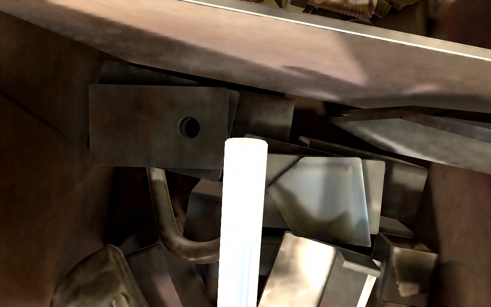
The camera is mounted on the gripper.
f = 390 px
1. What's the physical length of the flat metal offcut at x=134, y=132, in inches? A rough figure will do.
2 in
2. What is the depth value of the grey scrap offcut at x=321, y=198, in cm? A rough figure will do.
16 cm
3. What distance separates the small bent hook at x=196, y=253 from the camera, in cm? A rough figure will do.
16 cm
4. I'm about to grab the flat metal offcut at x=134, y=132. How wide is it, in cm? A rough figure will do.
3 cm
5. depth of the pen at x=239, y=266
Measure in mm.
96 mm
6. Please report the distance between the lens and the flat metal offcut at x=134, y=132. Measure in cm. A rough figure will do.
15 cm
